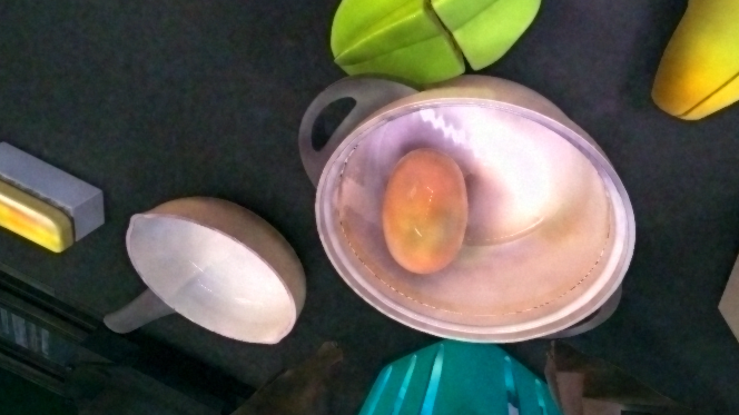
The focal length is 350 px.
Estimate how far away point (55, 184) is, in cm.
23.2
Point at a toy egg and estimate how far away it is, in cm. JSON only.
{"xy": [427, 180], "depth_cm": 14.4}
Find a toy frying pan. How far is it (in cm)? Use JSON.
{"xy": [190, 270], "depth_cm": 25.8}
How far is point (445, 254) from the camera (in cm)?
15.8
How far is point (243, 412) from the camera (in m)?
0.062
